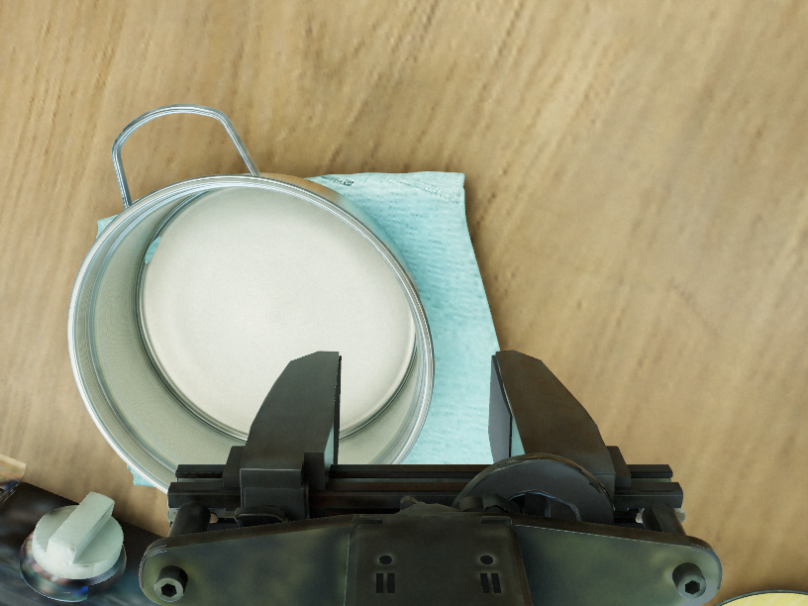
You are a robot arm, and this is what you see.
forward end effector travel left to the silver container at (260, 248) (centimetres) = 5
the point at (783, 558) depth along approach from the gripper tips (centimetres) = 3
the silver container lateral offset from jaws (centimetres) = left 4
forward reach from the fingertips to the point at (25, 519) (centimetres) = 5
